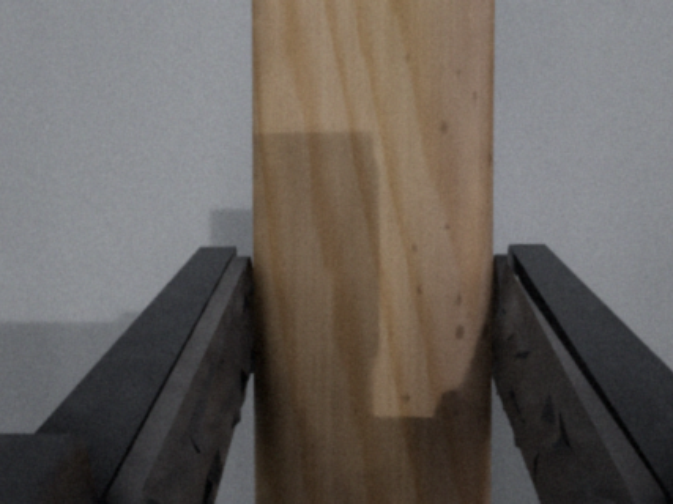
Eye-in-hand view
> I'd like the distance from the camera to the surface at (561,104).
169 millimetres
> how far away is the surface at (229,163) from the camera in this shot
175 millimetres
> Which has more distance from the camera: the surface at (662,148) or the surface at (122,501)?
the surface at (662,148)
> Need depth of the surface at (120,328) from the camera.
178 millimetres
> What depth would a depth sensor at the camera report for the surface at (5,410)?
181 millimetres
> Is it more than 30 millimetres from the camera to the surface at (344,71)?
yes
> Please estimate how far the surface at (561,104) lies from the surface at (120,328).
150 millimetres
